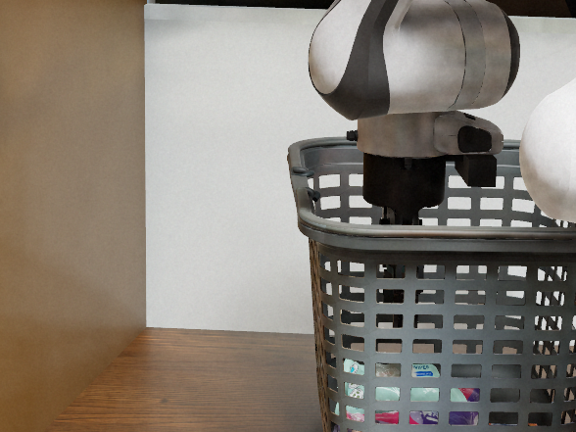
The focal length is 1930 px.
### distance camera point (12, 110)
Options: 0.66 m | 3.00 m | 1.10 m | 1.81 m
1.81 m

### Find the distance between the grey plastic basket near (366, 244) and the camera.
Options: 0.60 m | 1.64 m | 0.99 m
1.64 m

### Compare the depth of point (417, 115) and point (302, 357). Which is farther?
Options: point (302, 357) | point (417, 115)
point (302, 357)

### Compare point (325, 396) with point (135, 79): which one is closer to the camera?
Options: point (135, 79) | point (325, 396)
point (325, 396)

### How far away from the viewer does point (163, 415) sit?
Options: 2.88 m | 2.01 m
2.01 m

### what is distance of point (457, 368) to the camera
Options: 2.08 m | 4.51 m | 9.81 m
2.08 m

